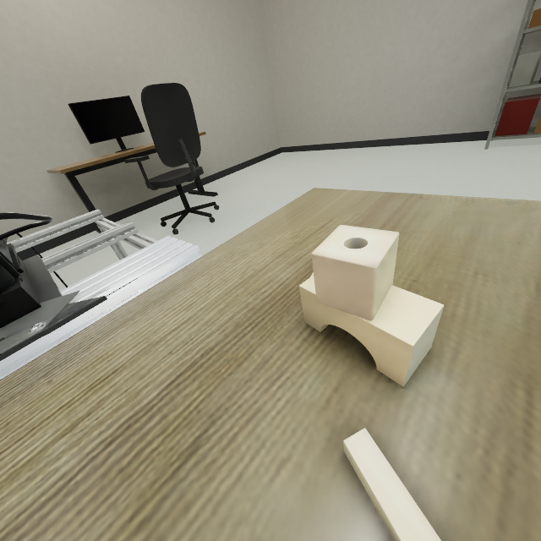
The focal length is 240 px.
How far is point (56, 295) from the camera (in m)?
0.248
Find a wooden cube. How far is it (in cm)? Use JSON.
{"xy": [347, 283], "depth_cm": 10.1}
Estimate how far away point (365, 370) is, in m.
0.119
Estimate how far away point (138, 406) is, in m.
0.127
